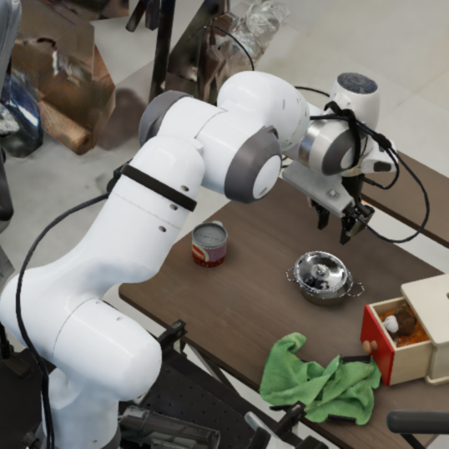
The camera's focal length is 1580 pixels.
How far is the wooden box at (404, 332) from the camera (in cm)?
274.1
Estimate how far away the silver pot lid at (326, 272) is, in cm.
292.2
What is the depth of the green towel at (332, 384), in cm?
271.3
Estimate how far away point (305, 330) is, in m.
2.824
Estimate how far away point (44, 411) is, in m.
2.229
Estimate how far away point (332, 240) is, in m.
3.000
